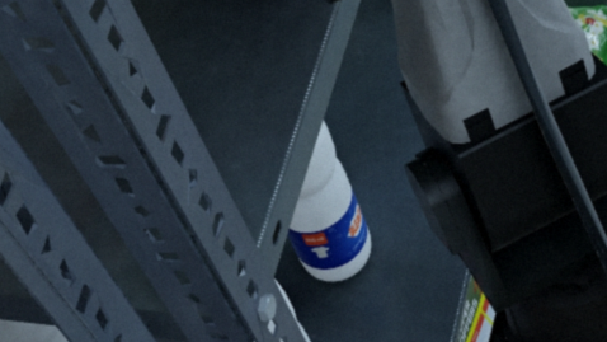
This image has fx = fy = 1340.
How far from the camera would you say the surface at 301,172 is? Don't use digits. seventy-six centimetres
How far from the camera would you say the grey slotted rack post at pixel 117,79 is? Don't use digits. fifty-five centimetres
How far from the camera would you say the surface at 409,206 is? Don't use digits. one hundred eighteen centimetres
